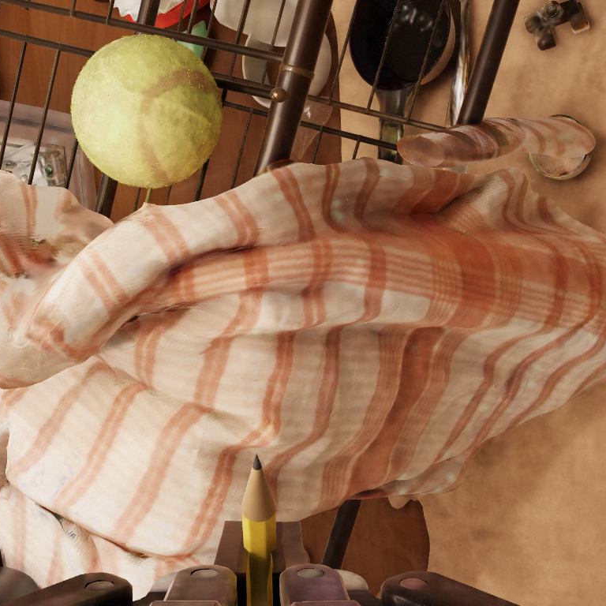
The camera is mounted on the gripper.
### Please report the left/right offset of the shoe rack @ (294, 56) from the gripper. Measure in mm. Tell me briefly.
Approximately 10 mm to the right.

### What is the separation between the fingertips and the tennis ball @ (156, 89)? Measure in mm. Tell me briefly.
It measures 197 mm.

### Tell me how much farther the gripper must advance to line up with the shoe rack @ (294, 56). Measure in mm. Tell me briefly.
The shoe rack @ (294, 56): 141 mm.

